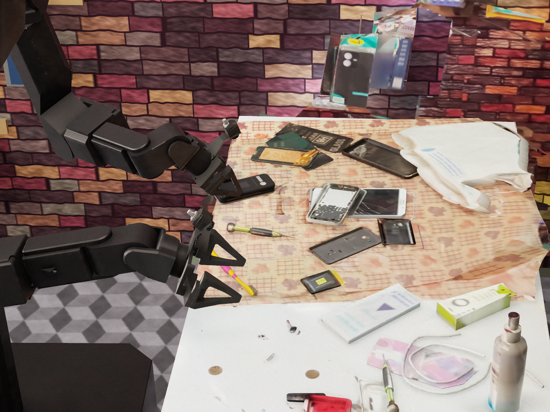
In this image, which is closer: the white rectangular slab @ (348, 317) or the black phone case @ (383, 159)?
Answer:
the white rectangular slab
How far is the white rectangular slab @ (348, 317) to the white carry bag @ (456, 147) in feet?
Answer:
2.0 ft
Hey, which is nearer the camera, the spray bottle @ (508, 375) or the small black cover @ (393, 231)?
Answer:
the spray bottle
